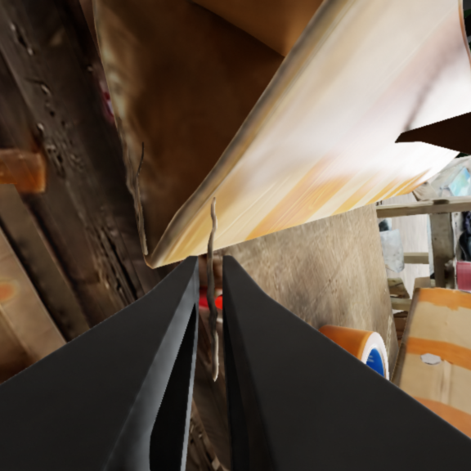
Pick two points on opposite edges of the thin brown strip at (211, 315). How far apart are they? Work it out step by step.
Physical size ≈ 5.2 cm
Opposite edges: (211, 203), (212, 378)
Size in the image = √((212 − 211)² + (378 − 203)²) = 175 px
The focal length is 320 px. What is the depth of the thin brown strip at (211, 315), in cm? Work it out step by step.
Distance from the camera = focal length × physical size / size in the image = 320 × 5.2 / 175 = 9.5 cm
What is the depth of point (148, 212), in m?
0.135
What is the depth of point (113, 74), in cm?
13.3
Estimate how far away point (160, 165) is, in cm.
14.5
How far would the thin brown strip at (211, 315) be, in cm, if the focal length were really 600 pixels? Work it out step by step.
Distance from the camera = focal length × physical size / size in the image = 600 × 5.2 / 175 = 17.8 cm
